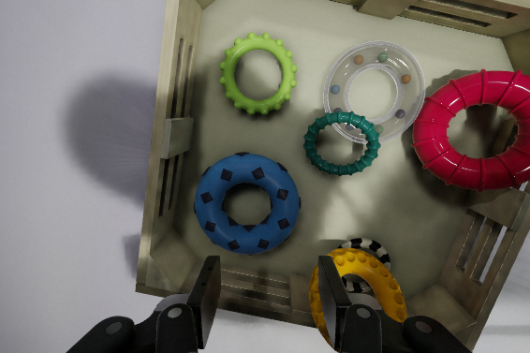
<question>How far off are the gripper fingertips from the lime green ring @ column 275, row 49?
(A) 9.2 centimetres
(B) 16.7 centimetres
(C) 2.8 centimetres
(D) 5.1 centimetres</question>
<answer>B</answer>
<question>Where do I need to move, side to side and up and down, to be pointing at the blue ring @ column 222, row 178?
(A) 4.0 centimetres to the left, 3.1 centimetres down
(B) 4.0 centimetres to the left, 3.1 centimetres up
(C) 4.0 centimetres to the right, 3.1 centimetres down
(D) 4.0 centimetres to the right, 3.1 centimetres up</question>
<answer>B</answer>
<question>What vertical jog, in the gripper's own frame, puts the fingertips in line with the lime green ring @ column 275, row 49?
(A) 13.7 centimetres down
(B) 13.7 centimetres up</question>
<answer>B</answer>
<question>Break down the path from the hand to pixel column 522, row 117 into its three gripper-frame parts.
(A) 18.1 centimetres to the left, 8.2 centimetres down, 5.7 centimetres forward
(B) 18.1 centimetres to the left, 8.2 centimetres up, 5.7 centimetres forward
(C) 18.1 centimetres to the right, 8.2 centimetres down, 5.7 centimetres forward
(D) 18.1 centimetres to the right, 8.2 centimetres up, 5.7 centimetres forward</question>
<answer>D</answer>
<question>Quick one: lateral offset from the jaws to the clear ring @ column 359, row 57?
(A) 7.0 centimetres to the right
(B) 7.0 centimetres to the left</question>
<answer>A</answer>
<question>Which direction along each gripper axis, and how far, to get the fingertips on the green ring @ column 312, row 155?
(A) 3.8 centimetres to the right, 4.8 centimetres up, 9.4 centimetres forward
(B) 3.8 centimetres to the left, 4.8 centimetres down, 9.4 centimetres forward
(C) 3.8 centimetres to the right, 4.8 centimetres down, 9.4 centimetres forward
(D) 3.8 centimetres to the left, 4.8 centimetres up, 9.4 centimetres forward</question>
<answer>A</answer>
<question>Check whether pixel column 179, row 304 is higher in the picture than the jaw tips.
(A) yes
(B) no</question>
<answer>B</answer>
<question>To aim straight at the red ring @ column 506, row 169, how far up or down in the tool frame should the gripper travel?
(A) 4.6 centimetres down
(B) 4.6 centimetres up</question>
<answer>B</answer>
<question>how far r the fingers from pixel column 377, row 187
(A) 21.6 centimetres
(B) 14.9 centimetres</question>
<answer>B</answer>
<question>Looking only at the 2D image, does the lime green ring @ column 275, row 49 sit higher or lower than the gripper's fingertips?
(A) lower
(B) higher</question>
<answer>B</answer>
